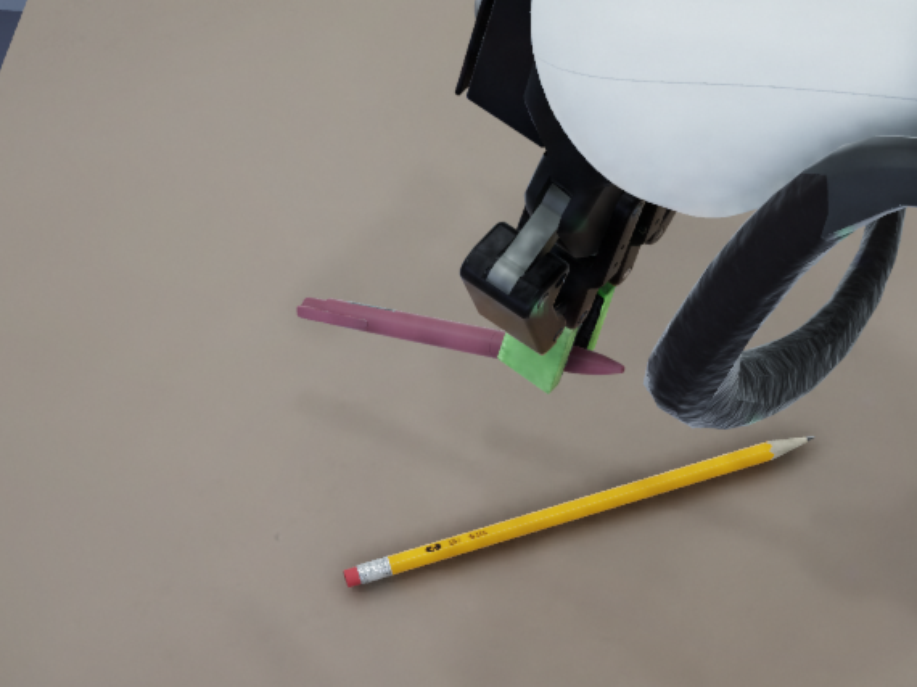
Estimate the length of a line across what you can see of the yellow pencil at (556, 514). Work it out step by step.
True size: about 18.4 cm
Edges: (345, 579), (813, 437)
Apparent size = sqrt((813 - 345)^2 + (579 - 437)^2) = 489 px
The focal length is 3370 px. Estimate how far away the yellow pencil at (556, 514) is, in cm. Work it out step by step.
Depth = focal length * true size / apparent size = 3370 * 18.4 / 489 = 126.8 cm
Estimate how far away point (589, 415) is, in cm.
128.1
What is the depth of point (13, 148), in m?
1.355
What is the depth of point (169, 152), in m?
1.351
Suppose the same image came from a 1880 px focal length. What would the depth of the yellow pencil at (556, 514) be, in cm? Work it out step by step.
Depth = focal length * true size / apparent size = 1880 * 18.4 / 489 = 70.7 cm
